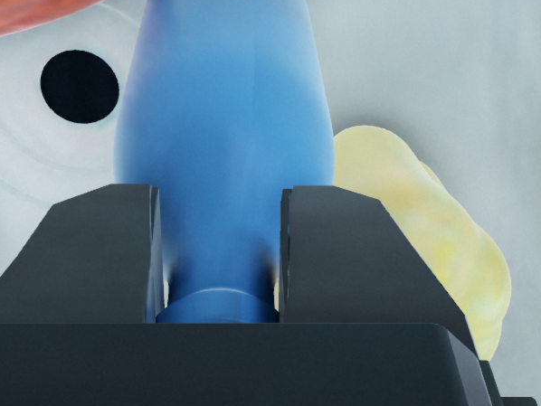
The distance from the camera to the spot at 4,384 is 4.5 cm.
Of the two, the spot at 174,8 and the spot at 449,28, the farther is the spot at 449,28.
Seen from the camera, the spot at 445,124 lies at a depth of 23.1 cm.
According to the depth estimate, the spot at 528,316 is 24.1 cm from the camera.
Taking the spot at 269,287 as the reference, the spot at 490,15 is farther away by 10.4 cm.
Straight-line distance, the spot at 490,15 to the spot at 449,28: 0.9 cm.
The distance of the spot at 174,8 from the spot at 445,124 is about 8.8 cm.
